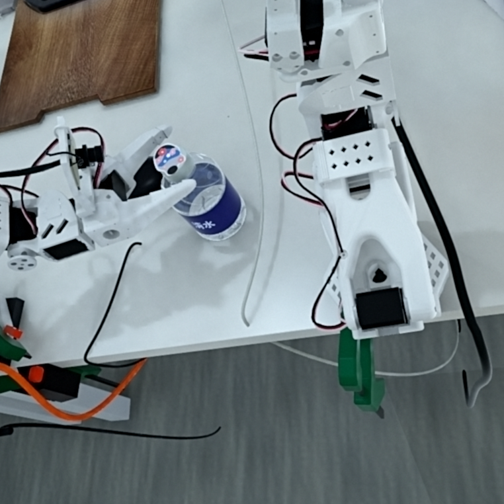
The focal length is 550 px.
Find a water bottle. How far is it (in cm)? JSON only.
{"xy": [217, 196], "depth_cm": 51.3}
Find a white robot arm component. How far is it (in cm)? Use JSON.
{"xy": [288, 10], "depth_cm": 29.8}
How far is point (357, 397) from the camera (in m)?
0.504
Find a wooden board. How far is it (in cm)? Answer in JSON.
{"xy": [112, 50], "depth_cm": 74.3}
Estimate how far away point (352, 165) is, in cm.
37.0
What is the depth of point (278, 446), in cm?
118.6
